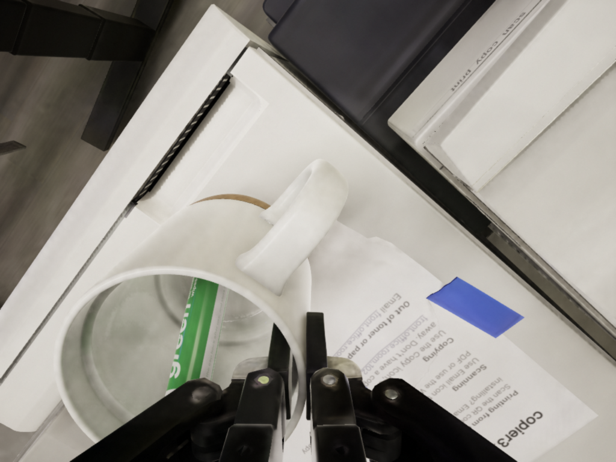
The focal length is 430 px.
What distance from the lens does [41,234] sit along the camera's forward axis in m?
1.344

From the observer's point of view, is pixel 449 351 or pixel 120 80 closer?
pixel 449 351

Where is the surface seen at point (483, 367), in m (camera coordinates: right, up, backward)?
(0.128, -0.099, -0.316)

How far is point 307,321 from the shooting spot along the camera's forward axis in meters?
0.168

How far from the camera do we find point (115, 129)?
1172mm

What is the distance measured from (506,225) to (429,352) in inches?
4.30

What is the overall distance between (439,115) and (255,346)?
6.31 inches

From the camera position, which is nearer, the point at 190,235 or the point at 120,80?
the point at 190,235

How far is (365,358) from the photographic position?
1.029 feet

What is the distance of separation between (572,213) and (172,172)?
0.239 m

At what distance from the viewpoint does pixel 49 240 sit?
0.327m

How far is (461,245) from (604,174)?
0.287 ft

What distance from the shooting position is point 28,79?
3.879 ft

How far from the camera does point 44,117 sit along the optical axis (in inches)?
47.96

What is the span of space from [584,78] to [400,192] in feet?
0.361

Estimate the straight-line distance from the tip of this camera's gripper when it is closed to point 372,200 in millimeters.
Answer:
120

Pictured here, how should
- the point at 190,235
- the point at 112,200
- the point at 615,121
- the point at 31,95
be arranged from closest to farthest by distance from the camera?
the point at 190,235 → the point at 615,121 → the point at 112,200 → the point at 31,95

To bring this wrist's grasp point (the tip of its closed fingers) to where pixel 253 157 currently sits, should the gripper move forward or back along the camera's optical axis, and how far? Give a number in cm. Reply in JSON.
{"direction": "forward", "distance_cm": 8.3}

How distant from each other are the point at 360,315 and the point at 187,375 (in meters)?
0.156

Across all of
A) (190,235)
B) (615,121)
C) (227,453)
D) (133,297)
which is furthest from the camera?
(615,121)

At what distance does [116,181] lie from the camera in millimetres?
273

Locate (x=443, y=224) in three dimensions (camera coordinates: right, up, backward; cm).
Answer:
(8.7, 0.4, -27.8)

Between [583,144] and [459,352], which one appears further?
[459,352]

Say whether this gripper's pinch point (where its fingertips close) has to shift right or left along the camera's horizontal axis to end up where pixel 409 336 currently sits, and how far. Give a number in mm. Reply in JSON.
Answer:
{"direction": "right", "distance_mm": 76}

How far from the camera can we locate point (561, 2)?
0.626ft

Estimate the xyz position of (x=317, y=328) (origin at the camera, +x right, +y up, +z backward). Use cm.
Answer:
(0.4, -3.7, -16.4)

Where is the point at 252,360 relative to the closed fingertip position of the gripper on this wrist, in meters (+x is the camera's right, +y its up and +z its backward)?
(-0.016, -0.003, 0.029)
